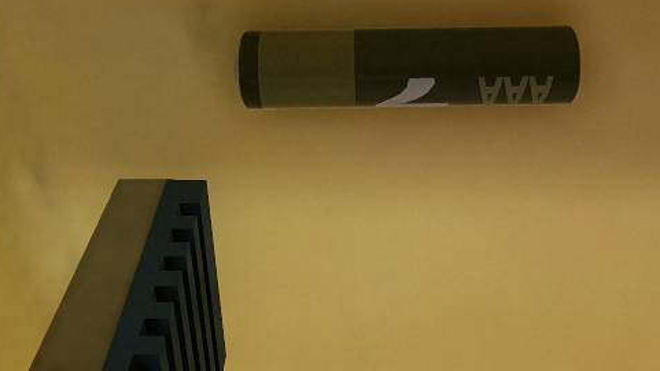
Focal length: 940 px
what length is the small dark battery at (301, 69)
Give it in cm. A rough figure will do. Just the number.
4
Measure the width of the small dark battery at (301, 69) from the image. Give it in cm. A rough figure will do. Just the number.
1
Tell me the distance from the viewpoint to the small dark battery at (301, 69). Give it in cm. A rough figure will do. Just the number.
12
